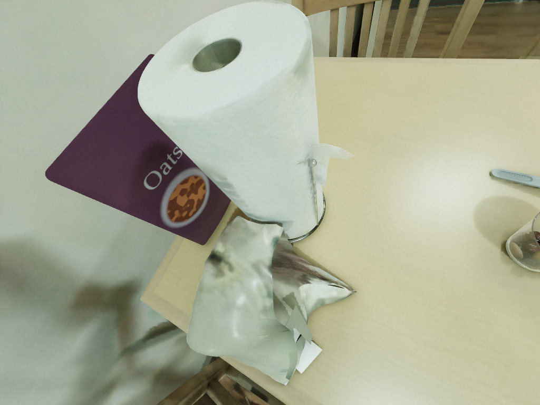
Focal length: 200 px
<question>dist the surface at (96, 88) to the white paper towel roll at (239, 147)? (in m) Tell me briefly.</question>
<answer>About 0.317 m, straight-line.</answer>
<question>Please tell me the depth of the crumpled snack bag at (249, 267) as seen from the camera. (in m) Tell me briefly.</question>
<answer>0.250 m.</answer>
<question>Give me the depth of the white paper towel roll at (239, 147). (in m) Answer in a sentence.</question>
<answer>That's 0.146 m.</answer>
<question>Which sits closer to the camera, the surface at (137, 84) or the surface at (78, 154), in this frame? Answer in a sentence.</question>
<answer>The surface at (78, 154) is closer.</answer>
